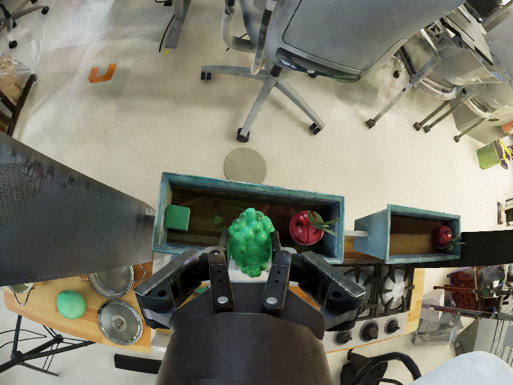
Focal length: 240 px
[request] What move in the plane perpendicular to the gripper's axis makes the tool tip face the silver pot lid located at (126, 325) head-on? Round it.
[reply] 25 cm to the left, 25 cm down
[request] Tell the distance of the fingers tips to the red radish located at (310, 227). Round it.
[reply] approx. 12 cm
[request] How far forward of the tool tip is the silver pot lid located at (126, 325), along the tool axis? Round it.
[reply] approx. 8 cm
